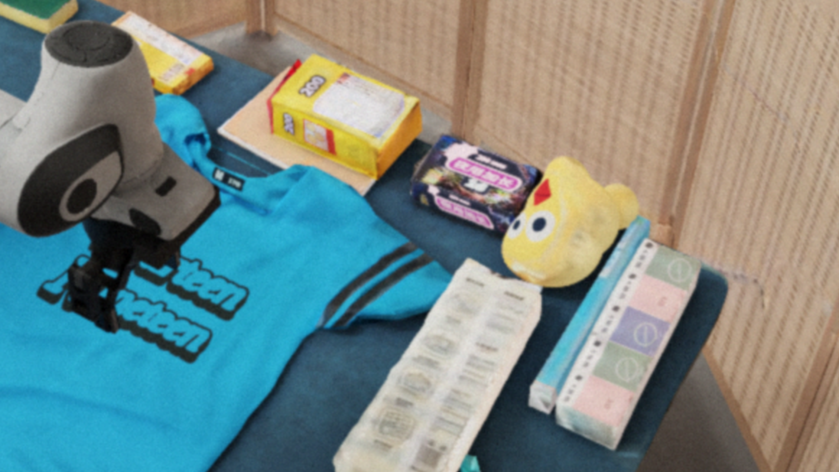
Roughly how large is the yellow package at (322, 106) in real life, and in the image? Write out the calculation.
Actual span ~ 18.2 cm
Edge pixels: (277, 86), (408, 144)
Span in the image = sqrt((408 - 277)**2 + (144 - 86)**2) = 143 px
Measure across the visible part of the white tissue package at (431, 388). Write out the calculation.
Actual span ~ 11.7 cm
Edge pixels: (392, 367), (485, 418)
Span in the image = sqrt((485 - 392)**2 + (418 - 367)**2) = 106 px
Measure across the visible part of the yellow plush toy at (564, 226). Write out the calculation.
Actual span ~ 11.0 cm
Edge pixels: (527, 203), (603, 251)
Span in the image = sqrt((603 - 527)**2 + (251 - 203)**2) = 90 px
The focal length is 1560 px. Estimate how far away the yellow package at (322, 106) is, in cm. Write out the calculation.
Depth = focal length * actual span / span in the image = 1560 * 18.2 / 143 = 198.5 cm
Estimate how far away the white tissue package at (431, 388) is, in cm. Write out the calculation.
Depth = focal length * actual span / span in the image = 1560 * 11.7 / 106 = 172.2 cm
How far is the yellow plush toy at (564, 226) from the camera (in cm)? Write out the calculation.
Depth = focal length * actual span / span in the image = 1560 * 11.0 / 90 = 190.7 cm
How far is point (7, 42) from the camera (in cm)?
209.0
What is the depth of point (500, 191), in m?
1.925
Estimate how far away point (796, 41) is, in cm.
218.2
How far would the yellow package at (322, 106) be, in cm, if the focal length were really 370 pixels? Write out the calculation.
Depth = focal length * actual span / span in the image = 370 * 18.2 / 143 = 47.1 cm
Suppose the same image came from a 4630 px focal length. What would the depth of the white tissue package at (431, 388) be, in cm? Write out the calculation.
Depth = focal length * actual span / span in the image = 4630 * 11.7 / 106 = 511.0 cm
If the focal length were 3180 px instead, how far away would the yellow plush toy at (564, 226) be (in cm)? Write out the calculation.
Depth = focal length * actual span / span in the image = 3180 * 11.0 / 90 = 388.7 cm
